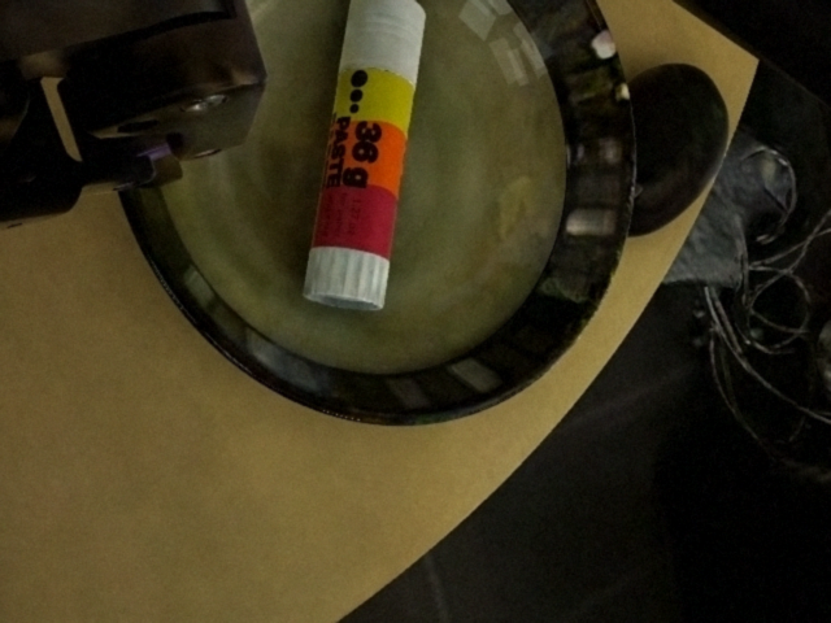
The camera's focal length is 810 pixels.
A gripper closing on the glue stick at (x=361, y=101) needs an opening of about 2.7 cm.
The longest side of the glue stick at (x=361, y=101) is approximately 8.7 cm.
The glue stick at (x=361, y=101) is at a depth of 28.8 cm.
